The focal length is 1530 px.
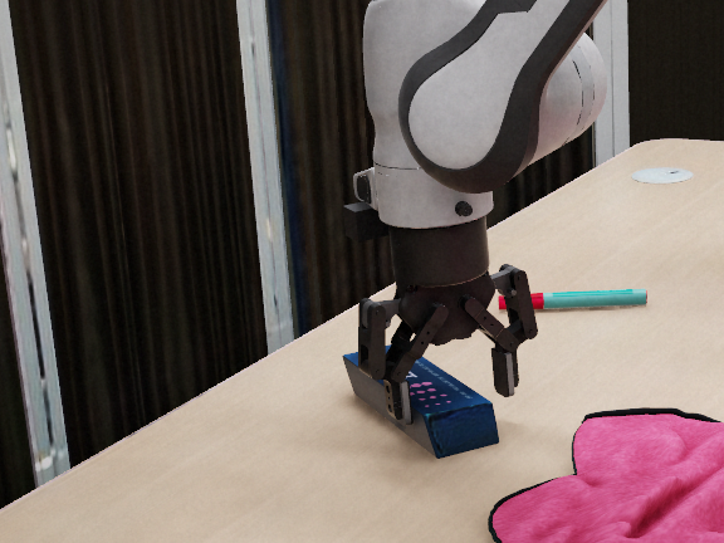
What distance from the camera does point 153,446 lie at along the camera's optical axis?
1249 mm

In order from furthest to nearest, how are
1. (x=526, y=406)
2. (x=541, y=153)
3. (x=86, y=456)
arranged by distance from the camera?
(x=86, y=456) > (x=526, y=406) > (x=541, y=153)

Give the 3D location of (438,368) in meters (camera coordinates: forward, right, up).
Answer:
(1.272, 0.063, -0.081)

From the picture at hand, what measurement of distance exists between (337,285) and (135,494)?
98.4cm

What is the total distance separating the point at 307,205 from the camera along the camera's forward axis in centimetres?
208.4

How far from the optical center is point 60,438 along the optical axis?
168.4 centimetres

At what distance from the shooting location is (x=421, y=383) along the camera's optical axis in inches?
48.93

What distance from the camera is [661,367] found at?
4.375 ft

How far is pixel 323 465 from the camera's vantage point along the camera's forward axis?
1.190 m

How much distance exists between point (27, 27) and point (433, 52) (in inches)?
28.16

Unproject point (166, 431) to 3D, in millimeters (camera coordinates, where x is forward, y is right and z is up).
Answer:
(1277, -163, -134)

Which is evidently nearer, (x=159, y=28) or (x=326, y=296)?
(x=159, y=28)

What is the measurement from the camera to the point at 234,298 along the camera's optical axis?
2007mm

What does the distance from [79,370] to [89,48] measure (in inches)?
14.13

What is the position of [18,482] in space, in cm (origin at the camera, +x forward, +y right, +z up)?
(161.9, -36.4, -22.3)

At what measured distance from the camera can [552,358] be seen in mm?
1373

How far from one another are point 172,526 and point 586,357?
0.440m

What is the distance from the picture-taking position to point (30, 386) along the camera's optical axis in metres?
1.634

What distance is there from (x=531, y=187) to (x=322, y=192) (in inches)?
12.13

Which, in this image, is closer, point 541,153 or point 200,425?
point 541,153

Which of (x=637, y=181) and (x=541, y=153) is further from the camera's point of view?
(x=637, y=181)

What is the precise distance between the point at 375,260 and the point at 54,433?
0.608 meters

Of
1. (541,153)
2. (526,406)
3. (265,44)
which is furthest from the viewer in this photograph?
(265,44)
